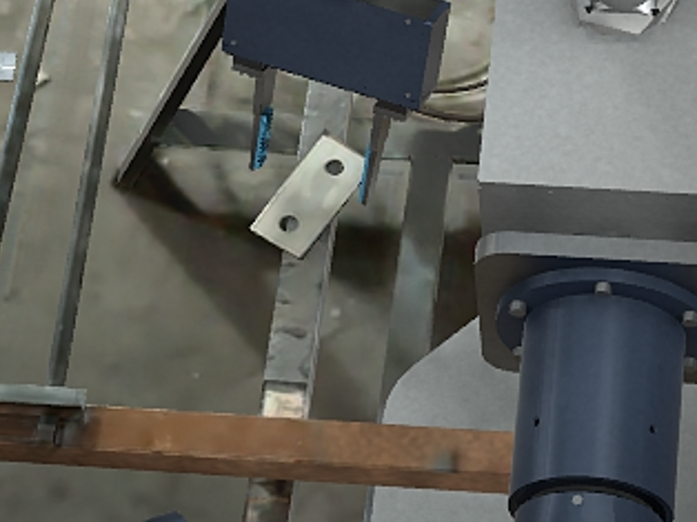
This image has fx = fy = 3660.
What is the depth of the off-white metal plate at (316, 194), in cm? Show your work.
Actual size ≈ 5.1 cm
Opposite edges: (286, 177), (337, 215)
Apparent size = √((337 - 286)² + (215 - 177)²) = 64 px
Depth = focal length · actual size / apparent size = 3660 · 5.1 / 64 = 291.7 cm
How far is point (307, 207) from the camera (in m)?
2.799
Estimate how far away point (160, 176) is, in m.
3.785
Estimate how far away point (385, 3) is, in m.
2.706
